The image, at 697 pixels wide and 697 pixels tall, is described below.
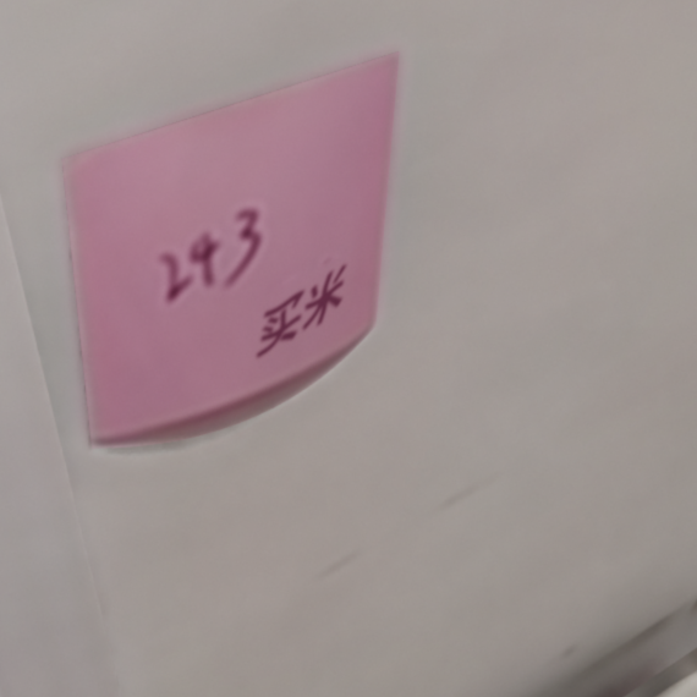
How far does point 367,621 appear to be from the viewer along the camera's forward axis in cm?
80.5

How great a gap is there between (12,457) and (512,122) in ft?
0.822

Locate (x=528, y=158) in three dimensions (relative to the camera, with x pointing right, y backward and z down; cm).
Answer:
(7.9, -63.3, -8.4)

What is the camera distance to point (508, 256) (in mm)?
669

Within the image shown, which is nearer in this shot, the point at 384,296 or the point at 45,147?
the point at 45,147

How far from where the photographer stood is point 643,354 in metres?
0.799

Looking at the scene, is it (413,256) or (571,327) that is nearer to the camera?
(413,256)

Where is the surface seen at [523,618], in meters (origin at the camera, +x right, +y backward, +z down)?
(0.110, -0.918, 0.169)

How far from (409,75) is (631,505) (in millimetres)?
433

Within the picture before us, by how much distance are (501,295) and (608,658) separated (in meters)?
0.444

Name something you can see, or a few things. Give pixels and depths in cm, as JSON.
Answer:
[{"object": "pink sticky note", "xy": [228, 309], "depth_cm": 57.0}]

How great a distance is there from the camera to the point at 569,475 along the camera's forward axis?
0.836m

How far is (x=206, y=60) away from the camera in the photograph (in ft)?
1.622

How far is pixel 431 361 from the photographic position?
2.249 feet

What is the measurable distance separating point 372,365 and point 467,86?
14.4 centimetres

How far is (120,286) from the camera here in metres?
0.534

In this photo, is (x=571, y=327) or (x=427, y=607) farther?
(x=427, y=607)

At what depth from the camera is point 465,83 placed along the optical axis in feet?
1.900
